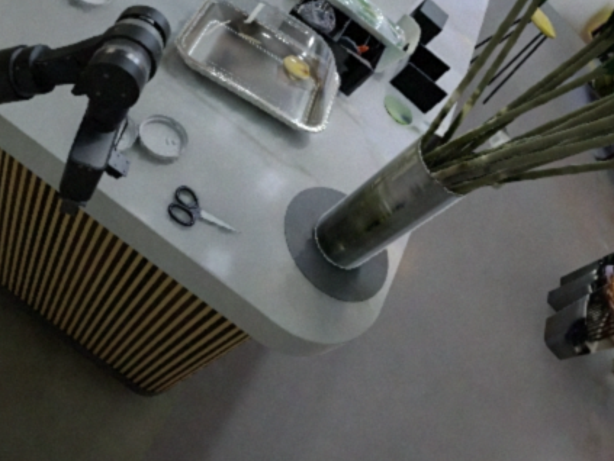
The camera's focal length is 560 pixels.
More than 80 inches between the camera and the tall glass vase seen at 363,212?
Nope
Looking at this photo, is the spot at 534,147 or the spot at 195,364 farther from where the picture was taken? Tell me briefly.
The spot at 195,364, it's more distant.
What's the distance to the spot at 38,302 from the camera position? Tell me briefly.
The depth is 61.2 inches.
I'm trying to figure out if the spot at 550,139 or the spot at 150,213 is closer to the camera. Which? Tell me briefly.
The nearer one is the spot at 550,139.
